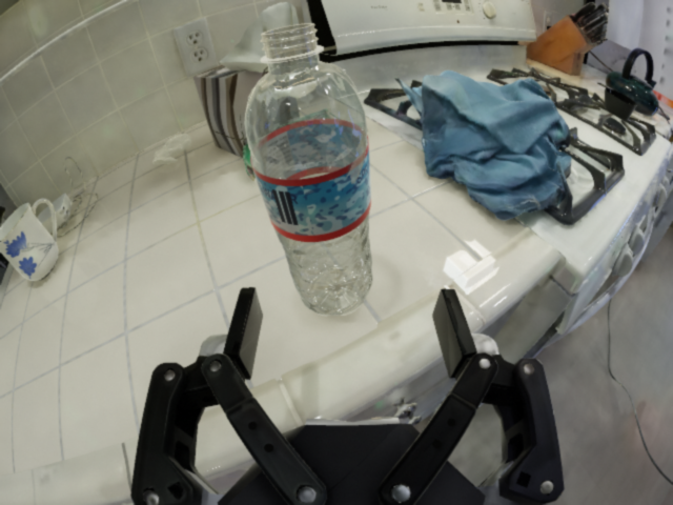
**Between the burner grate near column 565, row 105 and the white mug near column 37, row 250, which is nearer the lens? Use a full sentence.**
Between the white mug near column 37, row 250 and the burner grate near column 565, row 105, the one closer to the camera is the white mug.

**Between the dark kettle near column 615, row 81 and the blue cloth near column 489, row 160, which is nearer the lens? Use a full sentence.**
Between the blue cloth near column 489, row 160 and the dark kettle near column 615, row 81, the one closer to the camera is the blue cloth.

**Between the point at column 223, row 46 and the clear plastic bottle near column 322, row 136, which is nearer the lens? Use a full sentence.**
Between the clear plastic bottle near column 322, row 136 and the point at column 223, row 46, the one closer to the camera is the clear plastic bottle near column 322, row 136.

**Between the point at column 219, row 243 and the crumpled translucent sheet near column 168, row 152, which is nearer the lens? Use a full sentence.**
Between the crumpled translucent sheet near column 168, row 152 and the point at column 219, row 243, the one closer to the camera is the point at column 219, row 243.

